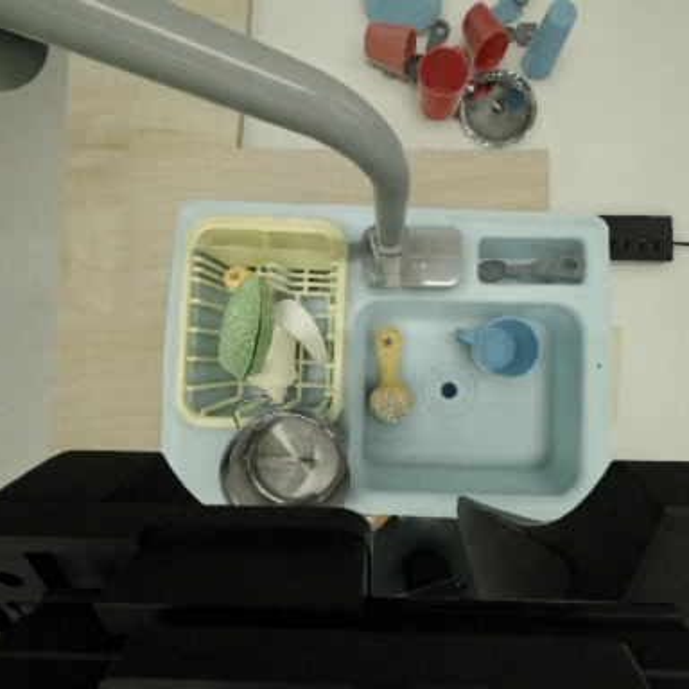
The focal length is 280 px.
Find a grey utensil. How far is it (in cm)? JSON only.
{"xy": [555, 270], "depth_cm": 25.6}
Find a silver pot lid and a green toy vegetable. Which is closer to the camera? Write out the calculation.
Silver pot lid: at (492, 106), depth ≈ 34.9 cm
Green toy vegetable: at (252, 298), depth ≈ 23.3 cm
Compare the depths: 23.3 < 34.9
Answer: green toy vegetable
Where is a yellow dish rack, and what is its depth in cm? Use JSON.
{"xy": [228, 232], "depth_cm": 24.9}
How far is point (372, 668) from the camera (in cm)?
2.5
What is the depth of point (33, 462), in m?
1.073
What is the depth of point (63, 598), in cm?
3.5
